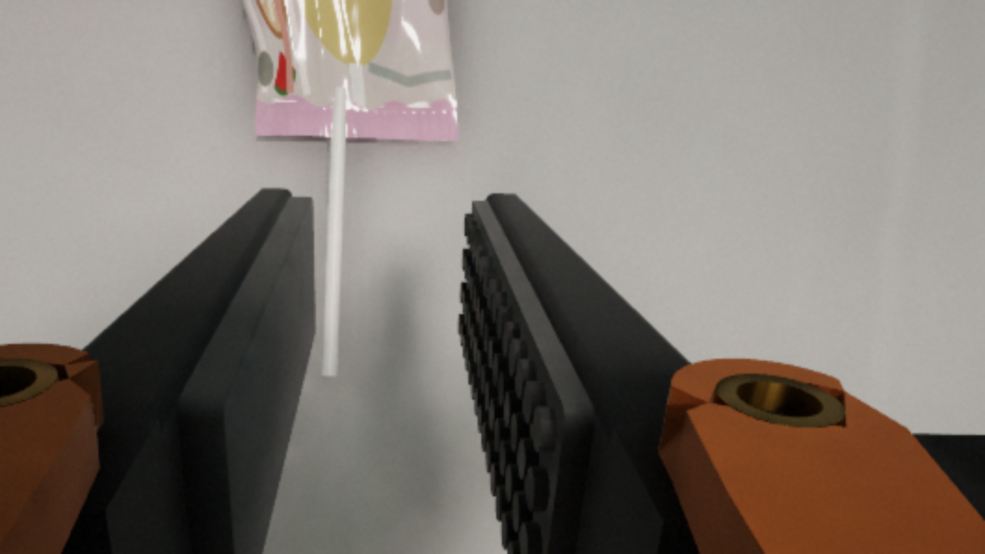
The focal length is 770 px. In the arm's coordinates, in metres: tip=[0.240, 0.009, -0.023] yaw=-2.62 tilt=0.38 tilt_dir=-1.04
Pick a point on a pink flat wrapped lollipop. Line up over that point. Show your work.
Pink flat wrapped lollipop: at (357, 75)
Going straight down, the gripper lands at: (387, 291)
Offset right in the picture ≈ -0.007 m
Offset up in the picture ≈ 0.043 m
Picture right, in the arm's axes = (cos(yaw), sin(yaw)) = (cos(-2.62), sin(-2.62)) = (-0.867, -0.498)
Picture up, in the arm's axes = (-sin(yaw), cos(yaw)) = (0.498, -0.867)
Move = offset right × picture right + offset up × picture up = -0.007 × (-0.867, -0.498) + 0.043 × (0.498, -0.867) = (0.027, -0.034) m
New position = tip + move = (0.240, 0.009) + (0.027, -0.034) = (0.267, -0.025) m
Length of the move = √(0.027² + (-0.034)²) = 0.043 m
Lined up to begin with (within 0.02 m)? 0.043 ≥ 0.02, so no
